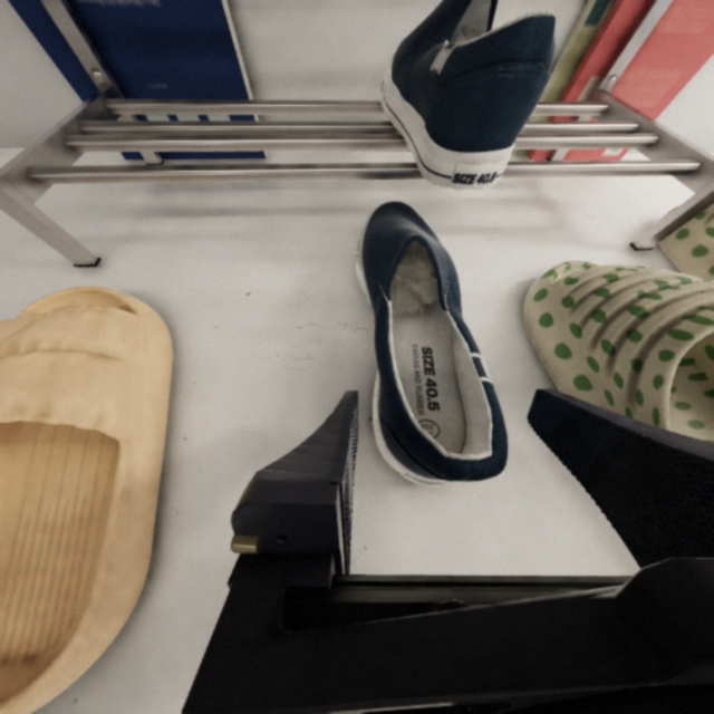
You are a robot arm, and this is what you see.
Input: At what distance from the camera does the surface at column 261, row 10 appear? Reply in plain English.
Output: It's 10.0 inches away.
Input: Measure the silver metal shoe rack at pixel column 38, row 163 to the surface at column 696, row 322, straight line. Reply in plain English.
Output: ~20.0 inches
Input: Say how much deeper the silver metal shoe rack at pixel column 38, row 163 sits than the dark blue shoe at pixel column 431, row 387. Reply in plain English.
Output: Around 1.2 inches deeper.
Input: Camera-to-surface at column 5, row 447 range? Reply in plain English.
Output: The camera is 5.3 inches from the surface at column 5, row 447.
